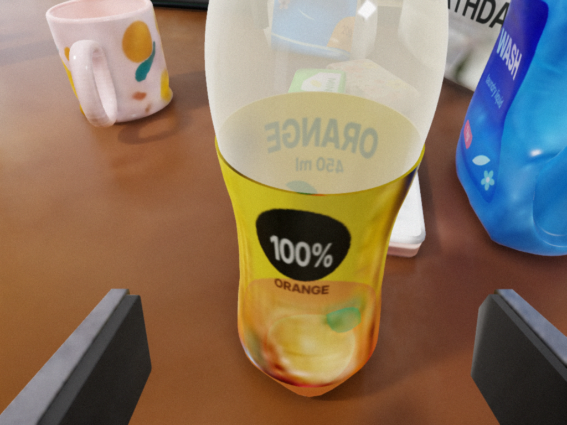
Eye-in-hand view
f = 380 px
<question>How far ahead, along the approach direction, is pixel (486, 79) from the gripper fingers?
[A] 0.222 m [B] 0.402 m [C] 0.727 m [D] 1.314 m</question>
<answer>[A]</answer>
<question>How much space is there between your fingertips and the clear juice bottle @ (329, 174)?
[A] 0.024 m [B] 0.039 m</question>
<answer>[B]</answer>
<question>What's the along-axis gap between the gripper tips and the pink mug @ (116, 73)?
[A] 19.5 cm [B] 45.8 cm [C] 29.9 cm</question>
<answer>[C]</answer>
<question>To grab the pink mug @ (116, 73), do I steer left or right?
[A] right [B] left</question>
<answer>[B]</answer>
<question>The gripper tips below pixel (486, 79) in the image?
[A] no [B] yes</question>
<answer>[B]</answer>
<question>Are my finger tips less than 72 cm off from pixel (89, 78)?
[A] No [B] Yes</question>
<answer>[B]</answer>
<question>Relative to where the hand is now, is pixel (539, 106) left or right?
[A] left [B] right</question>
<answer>[B]</answer>
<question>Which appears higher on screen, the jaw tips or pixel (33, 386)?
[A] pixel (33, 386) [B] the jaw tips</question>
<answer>[B]</answer>
